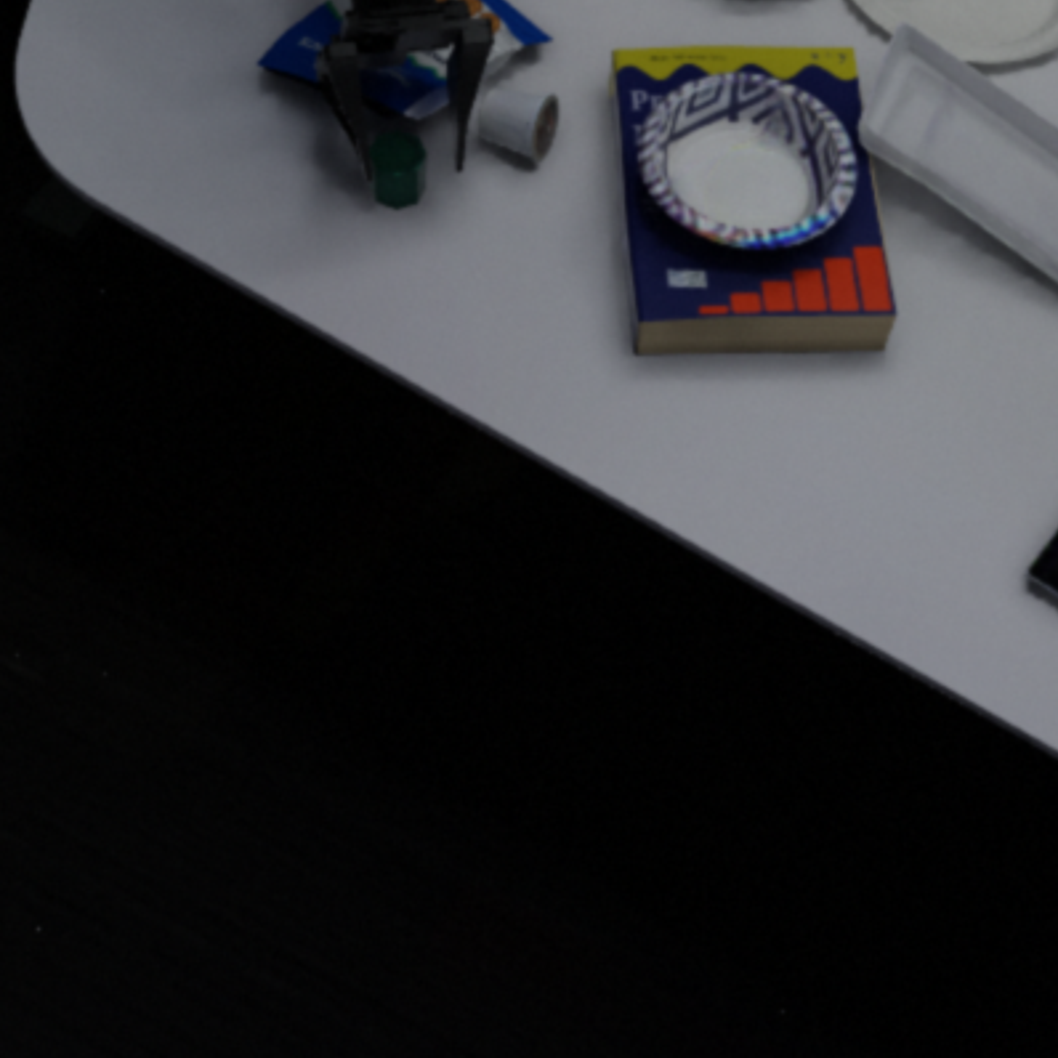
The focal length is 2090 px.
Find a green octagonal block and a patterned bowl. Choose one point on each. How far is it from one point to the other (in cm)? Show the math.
Green octagonal block: at (402, 150), depth ≈ 145.7 cm
Patterned bowl: at (719, 184), depth ≈ 147.6 cm
Offset in the image plane ≈ 22.1 cm
Depth offset = 147.6 − 145.7 = 1.9 cm
Distance = √(offset in the image plane² + depth offset²) = √(22.1² + 1.9²) = 22.2 cm
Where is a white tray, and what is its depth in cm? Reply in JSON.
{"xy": [1043, 190], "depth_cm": 156.1}
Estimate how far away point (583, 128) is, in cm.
154.2
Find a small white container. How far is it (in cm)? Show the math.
Pixel: (522, 112)
Edges: (478, 121), (555, 128)
Size in pixels = √((555 − 478)² + (128 − 121)²) = 77 px
Actual size ≈ 5.5 cm
Distance from the camera = focal length × actual size / size in pixels = 2090 × 5.5 / 77 = 149.3 cm
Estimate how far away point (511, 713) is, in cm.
209.9
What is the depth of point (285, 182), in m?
1.48
